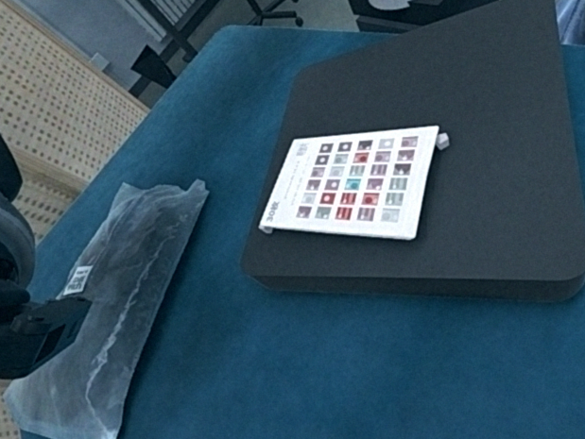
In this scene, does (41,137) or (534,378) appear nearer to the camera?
(534,378)

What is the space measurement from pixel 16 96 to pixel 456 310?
951mm

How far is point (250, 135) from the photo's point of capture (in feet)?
1.557

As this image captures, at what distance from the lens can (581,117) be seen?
7.85 inches

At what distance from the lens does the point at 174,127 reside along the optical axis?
634 millimetres

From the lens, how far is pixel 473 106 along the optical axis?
8.75 inches

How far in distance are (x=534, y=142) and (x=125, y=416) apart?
472 millimetres

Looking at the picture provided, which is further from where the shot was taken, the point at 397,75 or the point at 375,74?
the point at 375,74

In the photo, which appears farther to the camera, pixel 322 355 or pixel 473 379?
pixel 322 355

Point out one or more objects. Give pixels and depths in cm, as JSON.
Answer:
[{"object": "white box", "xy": [306, 191], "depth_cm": 26.6}, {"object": "translucent plastic bag", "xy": [40, 402], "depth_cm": 40.9}]

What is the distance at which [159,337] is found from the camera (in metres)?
0.378

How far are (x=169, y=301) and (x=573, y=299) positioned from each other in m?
0.415

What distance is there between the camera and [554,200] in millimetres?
152

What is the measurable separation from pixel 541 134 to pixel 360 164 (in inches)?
5.29

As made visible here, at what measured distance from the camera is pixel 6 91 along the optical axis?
79.8 centimetres

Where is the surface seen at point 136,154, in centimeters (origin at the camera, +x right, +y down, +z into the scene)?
(-26.7, -11.0, 67.1)

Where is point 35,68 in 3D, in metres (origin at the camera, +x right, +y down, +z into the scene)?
(-0.544, -0.326, 0.900)

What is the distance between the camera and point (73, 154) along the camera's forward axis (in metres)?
0.827
